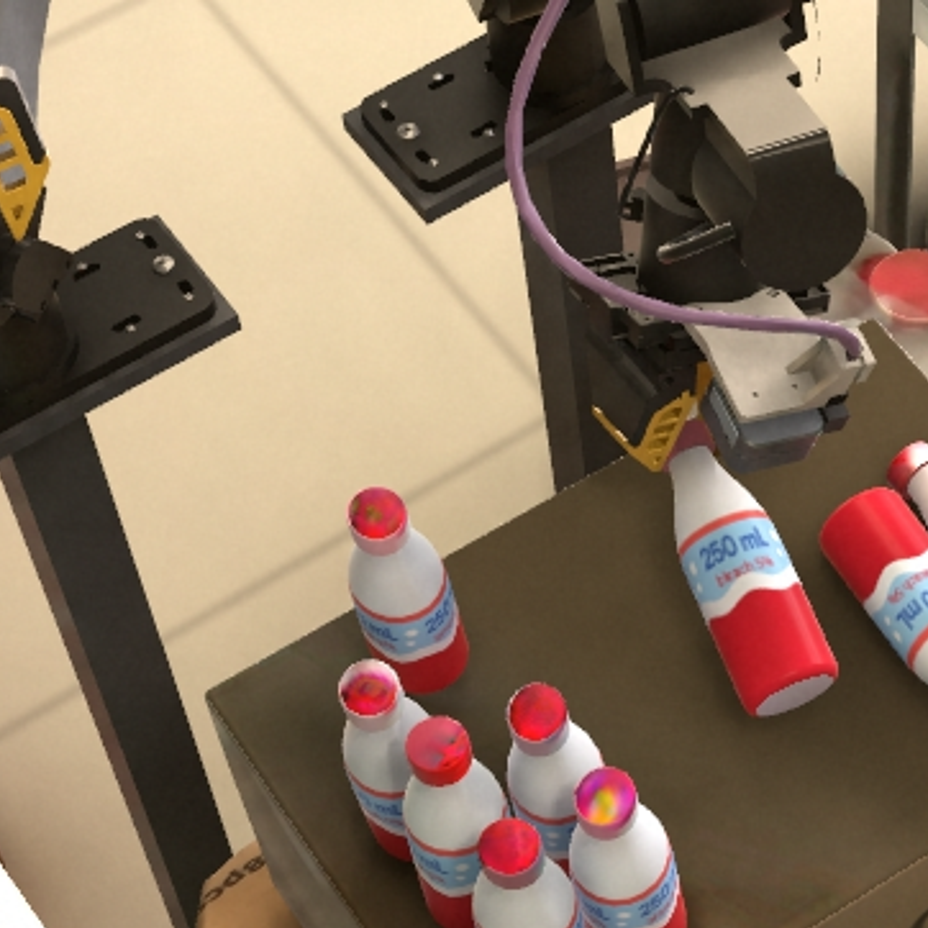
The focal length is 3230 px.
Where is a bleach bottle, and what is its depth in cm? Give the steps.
Location: (765, 657)
Edges: (690, 587), (782, 546)
Size in pixels = sqrt((782 - 690)**2 + (587 - 546)**2) = 101 px
Physical size ~ 4.6 cm
Depth = focal length * physical size / size in pixels = 3230 * 4.6 / 101 = 147.1 cm
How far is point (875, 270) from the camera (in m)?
2.314
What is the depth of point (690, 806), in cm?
148.0
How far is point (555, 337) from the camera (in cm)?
187.0
